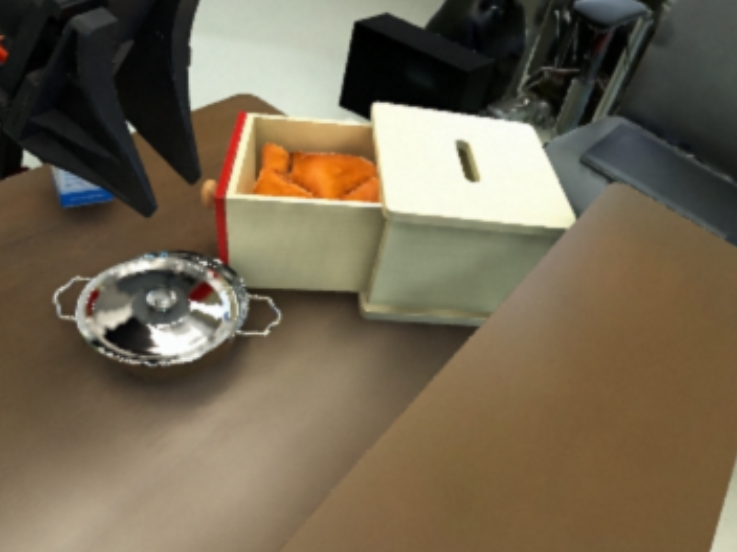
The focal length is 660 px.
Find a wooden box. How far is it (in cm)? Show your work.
Pixel: (436, 264)
Endpoints: (371, 319), (402, 106)
Apparent span = √((402 − 371)² + (319 − 106)²) = 215 px
Real span ≈ 18.0 cm
Distance = focal length × real span ÷ apparent span = 660 × 18.0 ÷ 215 = 55.3 cm
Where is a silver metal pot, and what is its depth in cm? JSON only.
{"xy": [189, 371], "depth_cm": 43.5}
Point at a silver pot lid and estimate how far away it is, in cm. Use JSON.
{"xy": [145, 302], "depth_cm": 43.7}
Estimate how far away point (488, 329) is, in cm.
37.1
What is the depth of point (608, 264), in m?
0.448
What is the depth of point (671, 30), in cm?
140.5
